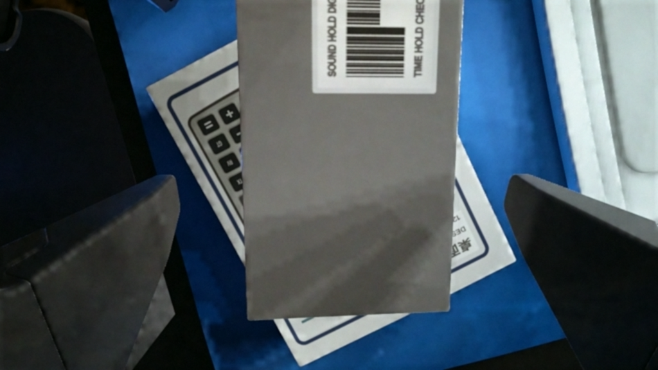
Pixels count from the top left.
Query: Estimate the sideways and vertical offset of the small box at column 346, row 85 from the gripper's line of sight.
Result: Translate 0.1 centimeters right and 2.3 centimeters up.
Query: What move in the plane perpendicular to the gripper's axis makes the tool tip face point column 222, row 61 head-on?
Result: Shift it 5.3 centimeters left and 0.6 centimeters up.
Query: Say whether point column 7, row 24 is less than 10 centimeters from the pincer tips. Return a boolean.
Result: false
Query: Could you estimate how far point column 627, row 63 is from the fingertips of the gripper?
Result: It measures 24.5 centimeters.
Query: How much more must the gripper move forward for its fingers to be level with the small box at column 346, row 85?
Result: That'd be 1.9 centimeters.
Query: Given the gripper's current pointing direction, how far ahead of the fingertips is point column 222, row 61?
Result: Roughly 12.9 centimeters.
